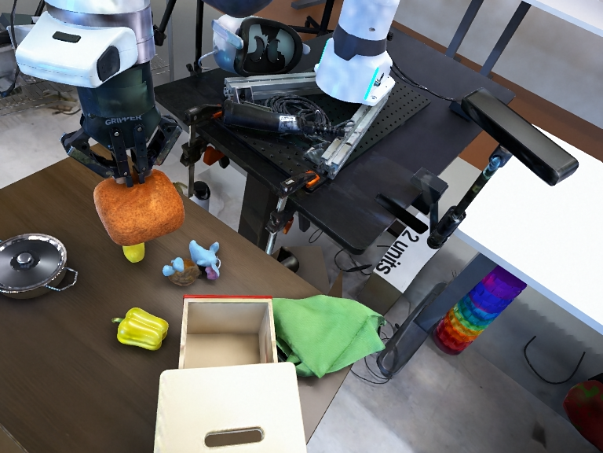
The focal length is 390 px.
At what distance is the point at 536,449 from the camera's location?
1.275 metres

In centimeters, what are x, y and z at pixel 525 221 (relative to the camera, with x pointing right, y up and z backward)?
(50.8, 1.2, -87.2)

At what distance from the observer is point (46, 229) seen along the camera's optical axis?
0.612 metres

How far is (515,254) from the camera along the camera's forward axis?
2.601ft

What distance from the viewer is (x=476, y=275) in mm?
1154

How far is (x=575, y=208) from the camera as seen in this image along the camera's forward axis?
951 millimetres

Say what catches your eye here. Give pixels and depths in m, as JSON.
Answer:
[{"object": "black cylinder", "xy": [279, 123], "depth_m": 0.802}, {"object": "green cloth", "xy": [304, 326], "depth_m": 0.579}, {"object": "yellow bell pepper", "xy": [144, 325], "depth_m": 0.509}, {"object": "headset", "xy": [246, 57], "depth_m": 0.871}, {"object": "silver cookware", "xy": [27, 254], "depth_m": 0.535}]

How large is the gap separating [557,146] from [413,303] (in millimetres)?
1152

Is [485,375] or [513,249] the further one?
[485,375]

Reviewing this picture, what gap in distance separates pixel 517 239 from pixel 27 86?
2202 millimetres

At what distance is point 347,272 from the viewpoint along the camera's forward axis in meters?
1.576

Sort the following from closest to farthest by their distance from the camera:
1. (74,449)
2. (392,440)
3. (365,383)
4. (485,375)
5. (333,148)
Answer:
1. (74,449)
2. (333,148)
3. (392,440)
4. (365,383)
5. (485,375)

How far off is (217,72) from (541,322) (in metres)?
1.603

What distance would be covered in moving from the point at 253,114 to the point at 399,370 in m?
0.989

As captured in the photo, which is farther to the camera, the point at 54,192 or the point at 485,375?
the point at 485,375

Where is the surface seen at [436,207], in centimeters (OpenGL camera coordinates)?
(30.0, 4.3, -85.3)

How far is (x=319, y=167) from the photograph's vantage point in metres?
0.788

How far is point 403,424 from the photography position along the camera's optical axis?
1.232 metres
